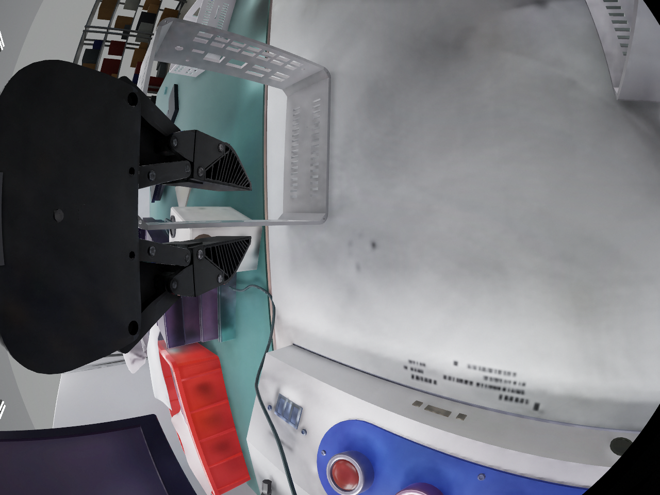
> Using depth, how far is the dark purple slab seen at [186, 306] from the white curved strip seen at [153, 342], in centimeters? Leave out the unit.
21.3
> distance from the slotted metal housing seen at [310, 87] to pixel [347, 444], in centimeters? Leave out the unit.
27.3
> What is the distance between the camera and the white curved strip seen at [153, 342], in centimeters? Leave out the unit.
43.7
